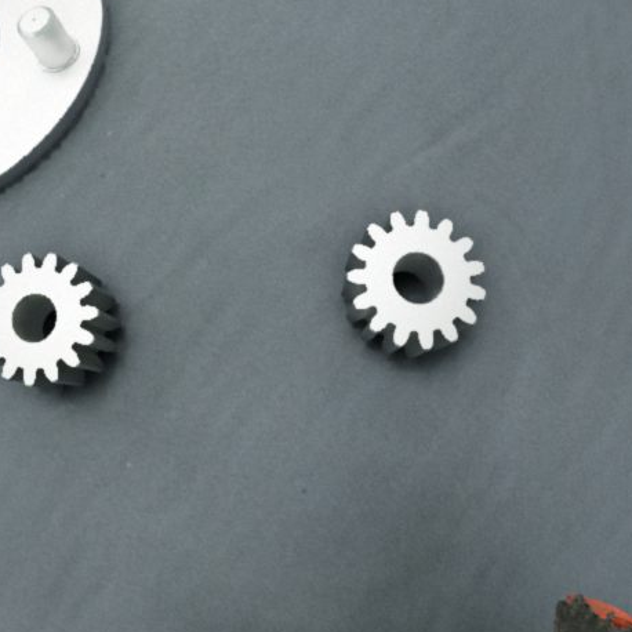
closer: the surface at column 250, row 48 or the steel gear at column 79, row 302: The steel gear at column 79, row 302
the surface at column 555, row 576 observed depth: 0.196 metres
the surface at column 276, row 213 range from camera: 0.211 metres
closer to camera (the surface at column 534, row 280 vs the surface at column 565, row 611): The surface at column 565, row 611
